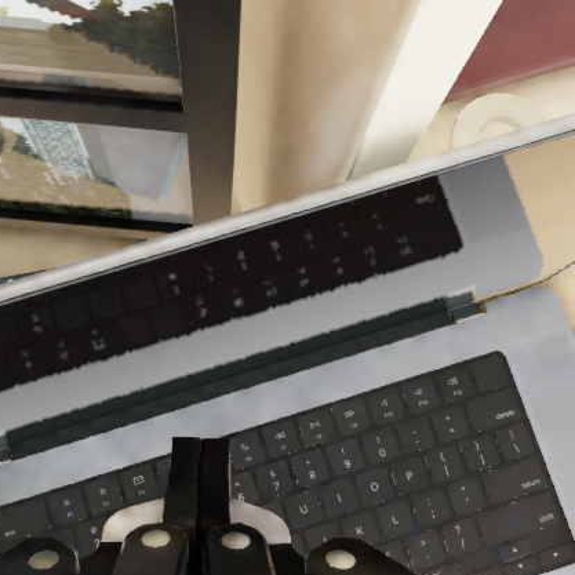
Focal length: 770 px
Question: How much must you move, and which ways, to put your fingers on pixel (21, 44)?
Answer: Left: 2.3 inches, up: 3.8 inches, forward: 3.9 inches

Question: Where's pixel (422, 421) relative to the claw, left or right?
Answer: Right

Question: For this image, determine the depth of pixel (422, 421).
Answer: 15.8 inches

